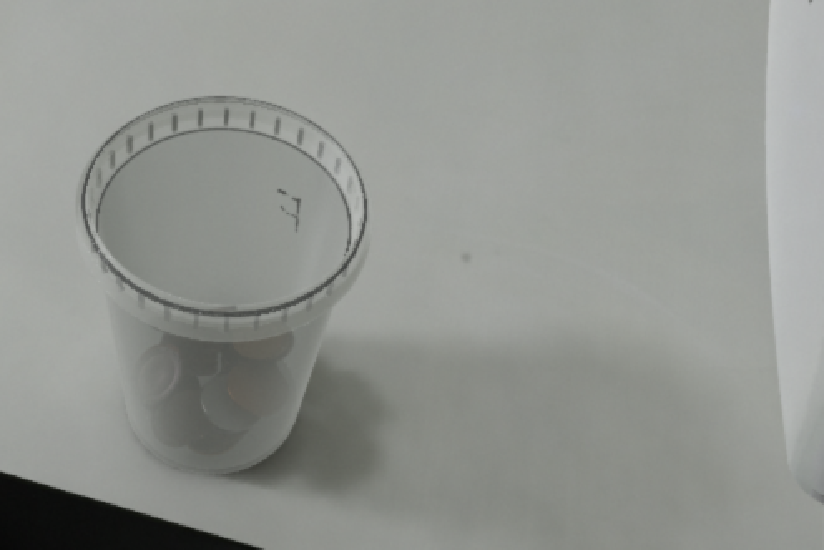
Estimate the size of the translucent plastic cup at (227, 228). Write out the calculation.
True span ≈ 14.3 cm
Edge pixels: (190, 100), (287, 435)
Apparent span = sqrt((287 - 190)^2 + (435 - 100)^2) = 349 px
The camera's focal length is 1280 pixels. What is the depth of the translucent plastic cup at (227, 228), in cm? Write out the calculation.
Distance from the camera = focal length * true span / apparent span = 1280 * 14.3 / 349 = 52.4 cm
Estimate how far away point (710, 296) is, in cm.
61.7
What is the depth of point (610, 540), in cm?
52.7
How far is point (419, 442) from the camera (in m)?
0.548
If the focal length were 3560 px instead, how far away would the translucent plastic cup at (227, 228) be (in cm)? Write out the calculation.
Distance from the camera = focal length * true span / apparent span = 3560 * 14.3 / 349 = 145.9 cm
